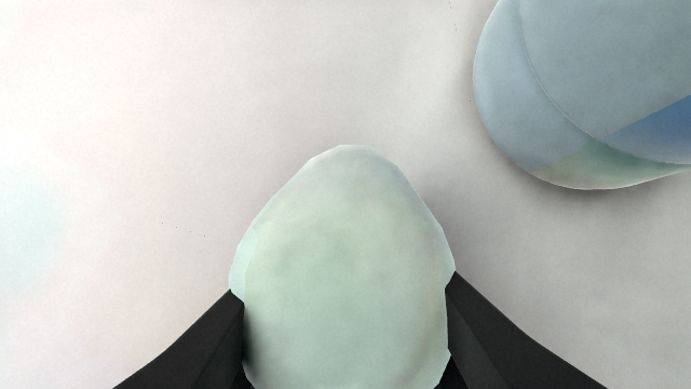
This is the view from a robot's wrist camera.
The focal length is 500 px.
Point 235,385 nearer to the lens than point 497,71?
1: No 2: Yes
2

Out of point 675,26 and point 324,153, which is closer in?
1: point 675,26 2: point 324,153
1

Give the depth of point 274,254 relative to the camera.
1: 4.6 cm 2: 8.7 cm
2

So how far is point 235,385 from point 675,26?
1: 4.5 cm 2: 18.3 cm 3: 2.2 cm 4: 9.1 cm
4

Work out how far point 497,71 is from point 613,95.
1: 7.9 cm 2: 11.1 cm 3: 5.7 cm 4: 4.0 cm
4

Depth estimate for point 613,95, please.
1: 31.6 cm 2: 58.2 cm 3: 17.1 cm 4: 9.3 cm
4

